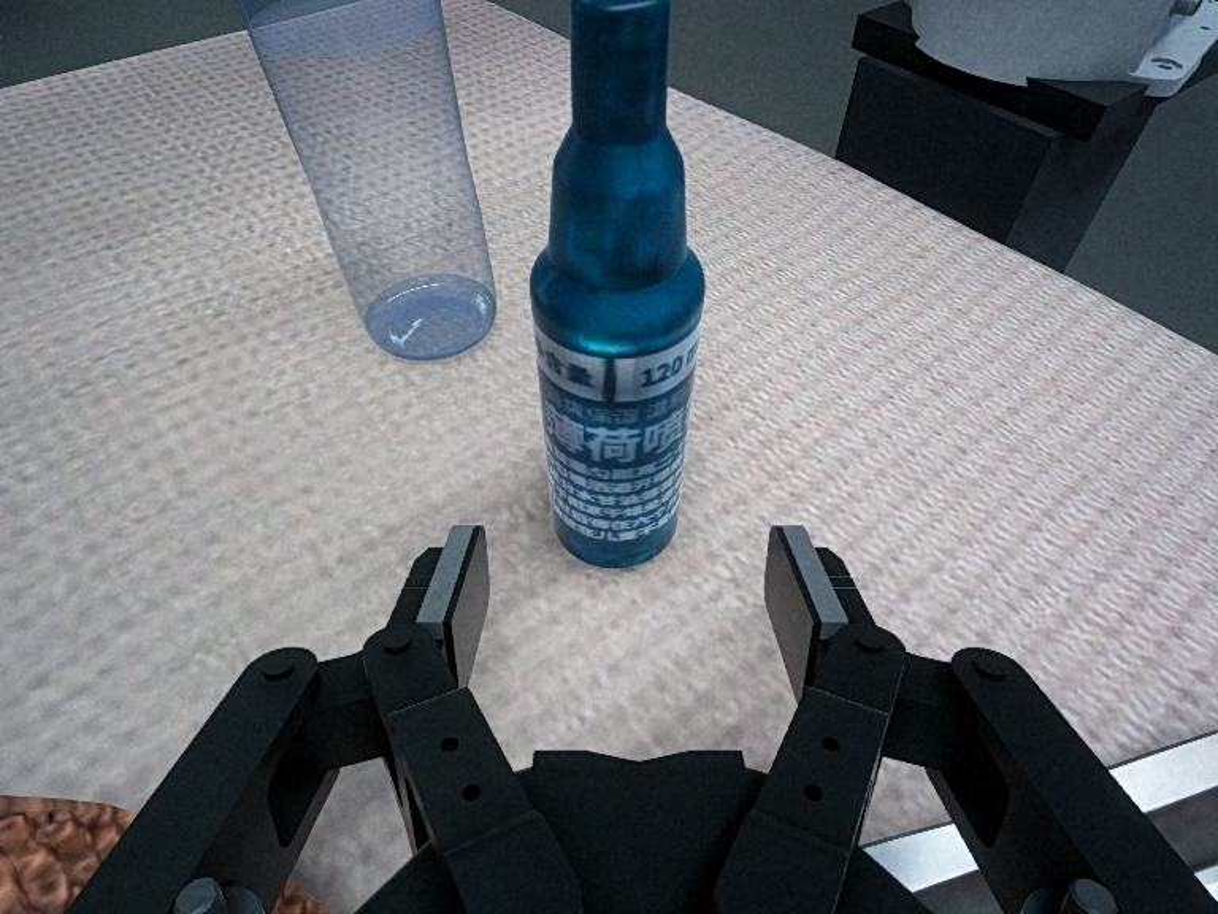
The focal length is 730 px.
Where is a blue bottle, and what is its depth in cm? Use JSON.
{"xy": [624, 399], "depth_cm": 16.9}
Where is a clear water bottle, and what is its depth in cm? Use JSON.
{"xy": [394, 118], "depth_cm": 21.2}
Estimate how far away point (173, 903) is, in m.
0.087
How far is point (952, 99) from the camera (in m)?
0.449
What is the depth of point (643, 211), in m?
0.142
